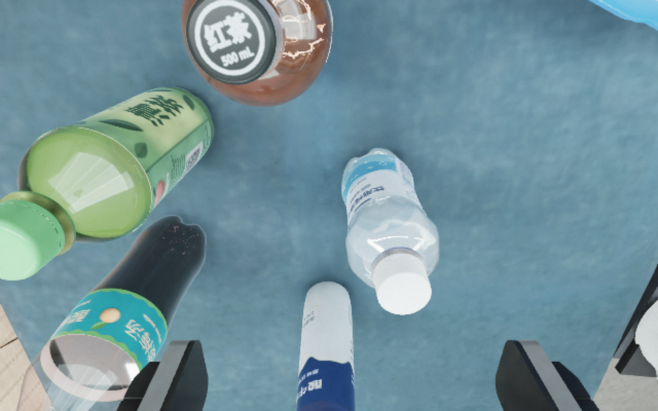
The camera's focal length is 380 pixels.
Q: Does the clear water bottle @ x=395, y=227 sit on the left-hand side of the gripper in this picture? Answer yes or no.
A: no
Q: Work out where to send the fingers, relative to themselves, to reach the surface at x=552, y=60. Measure in m. Digits only. Use signs: + is right and down and forward.
A: [0.174, -0.054, 0.243]
Q: Before grasping the green bottle @ x=110, y=165, does the gripper need to go left? Answer yes or no.
A: yes
Q: How far away is the surface at x=191, y=160 from the hand's fingertips? Measure in m. Digits only.
A: 0.209
Q: Give the two-axis move, ignoring depth, that centers the gripper on the surface at x=424, y=373. Measure in m. Digits only. Use signs: + is right and down.
A: [0.111, 0.312]
Q: What up/down adjustment of the end effector, in its own frame, centers it on the green bottle @ x=110, y=165? Measure in m. Digits only. Count down as positive.
A: -0.020
Q: How much more forward travel do the fingers need to be level with the clear water bottle @ x=395, y=227? Measure in m. Digits only.
A: 0.110
